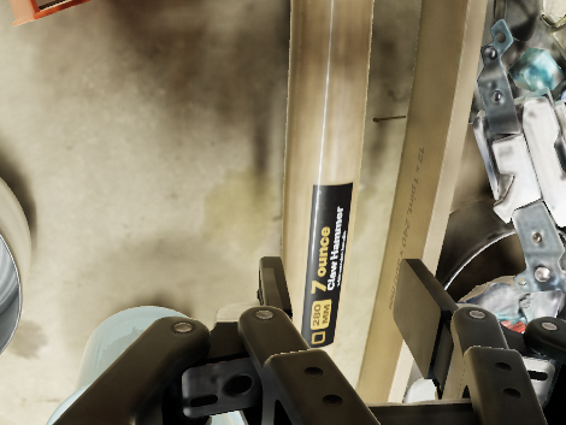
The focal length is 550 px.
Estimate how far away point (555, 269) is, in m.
0.189
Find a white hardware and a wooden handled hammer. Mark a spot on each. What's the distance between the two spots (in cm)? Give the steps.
White hardware: pixel (526, 127), depth ≈ 16.9 cm
Wooden handled hammer: pixel (325, 177), depth ≈ 18.9 cm
Offset across the image ≈ 7.1 cm
Depth offset = 18.9 - 16.9 = 2.0 cm
Distance = √(offset across the image² + depth offset²) = √(7.1² + 2.0²) = 7.4 cm
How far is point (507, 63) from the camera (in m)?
0.191
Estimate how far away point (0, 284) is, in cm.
20.7
